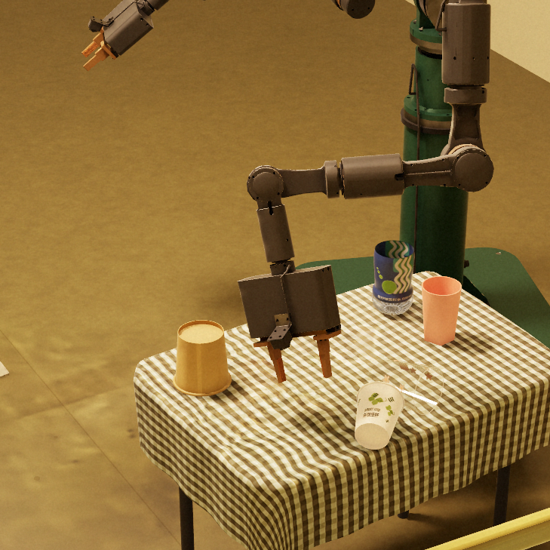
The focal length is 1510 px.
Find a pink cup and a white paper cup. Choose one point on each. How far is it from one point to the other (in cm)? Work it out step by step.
Pink cup: at (434, 322), depth: about 245.1 cm
White paper cup: at (379, 426), depth: about 219.0 cm
Gap across the image: about 17.0 cm
Depth gap = 245.1 - 219.0 = 26.1 cm
Distance = sqrt(gap across the image^2 + depth gap^2) = sqrt(17.0^2 + 26.1^2) = 31.1 cm
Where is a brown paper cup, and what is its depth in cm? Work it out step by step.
Position in the image: (196, 366)
Edges: (202, 319), (202, 396)
Size in the image = 396 - 319 = 77 px
Physical size: about 12.1 cm
Distance from the camera = focal length * physical size / size in the image = 1510 * 12.1 / 77 = 237.3 cm
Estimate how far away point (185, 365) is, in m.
2.302
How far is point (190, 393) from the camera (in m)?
2.315
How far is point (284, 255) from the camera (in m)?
2.177
